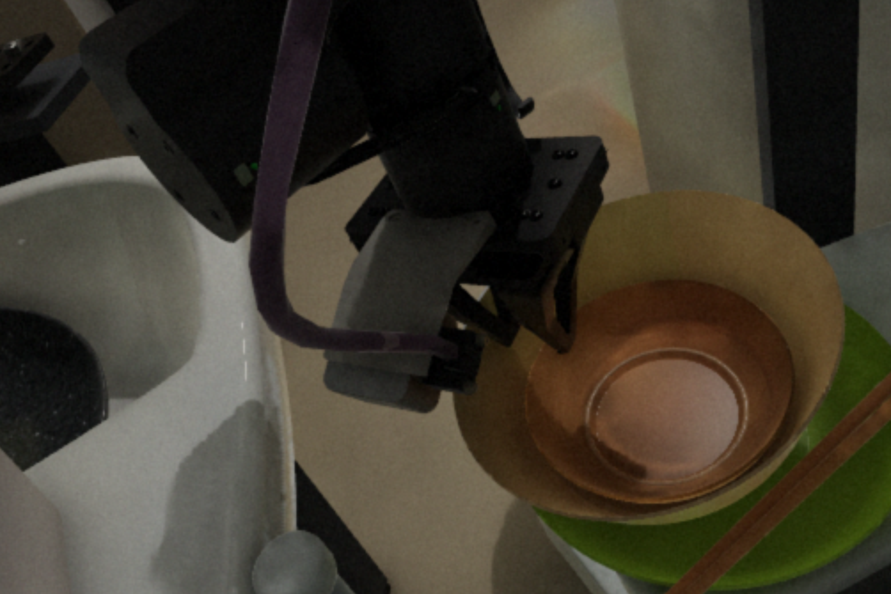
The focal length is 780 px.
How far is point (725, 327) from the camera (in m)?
0.39
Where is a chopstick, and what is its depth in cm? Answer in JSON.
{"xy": [762, 527], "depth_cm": 32.3}
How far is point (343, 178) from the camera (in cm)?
210.1
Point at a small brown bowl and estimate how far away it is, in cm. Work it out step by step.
Location: (625, 380)
Edges: (571, 481), (751, 301)
Apparent size = √((751 - 571)² + (481 - 301)²) = 255 px
Physical size ≈ 12.3 cm
Distance from the camera = focal length · physical size / apparent size = 780 · 12.3 / 255 = 37.6 cm
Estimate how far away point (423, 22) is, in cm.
26.0
